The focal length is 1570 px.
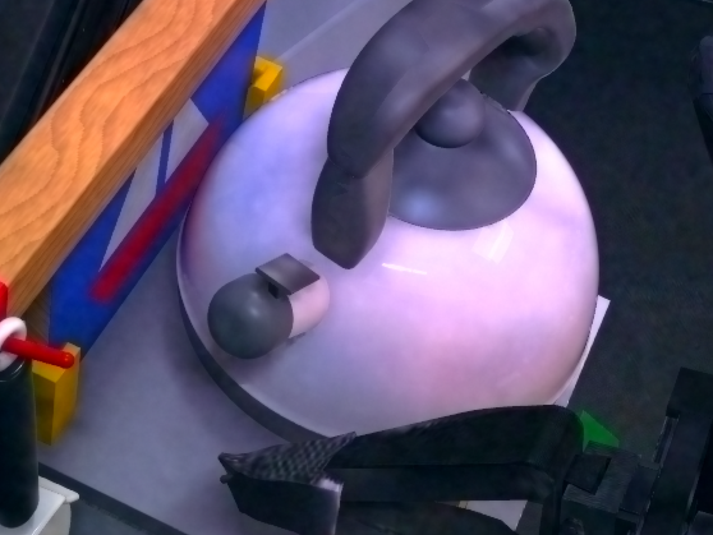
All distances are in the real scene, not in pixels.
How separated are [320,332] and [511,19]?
9.5cm

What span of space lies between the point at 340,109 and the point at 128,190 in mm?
75

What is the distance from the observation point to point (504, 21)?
1.261 feet

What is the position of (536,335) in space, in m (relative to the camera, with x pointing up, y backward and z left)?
(-0.018, -0.424, -0.048)

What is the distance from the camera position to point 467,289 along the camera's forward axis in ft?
1.349

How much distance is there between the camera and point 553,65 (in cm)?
43.9

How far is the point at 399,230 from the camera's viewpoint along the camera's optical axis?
1.346 feet

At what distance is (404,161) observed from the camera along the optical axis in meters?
0.412

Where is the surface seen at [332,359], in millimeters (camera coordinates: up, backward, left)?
(-24, -415, 6)

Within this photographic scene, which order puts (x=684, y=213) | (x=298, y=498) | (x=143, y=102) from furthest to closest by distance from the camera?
(x=684, y=213)
(x=143, y=102)
(x=298, y=498)

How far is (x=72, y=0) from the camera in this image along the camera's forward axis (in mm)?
784

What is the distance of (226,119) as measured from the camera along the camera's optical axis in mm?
483

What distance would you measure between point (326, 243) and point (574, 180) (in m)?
0.086

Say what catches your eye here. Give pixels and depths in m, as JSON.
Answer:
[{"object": "white domed container", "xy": [329, 266], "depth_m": 0.410}]

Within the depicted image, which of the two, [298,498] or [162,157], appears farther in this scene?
[162,157]

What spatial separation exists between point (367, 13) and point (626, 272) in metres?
0.172

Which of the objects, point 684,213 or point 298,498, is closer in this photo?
point 298,498

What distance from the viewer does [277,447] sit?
1.188ft
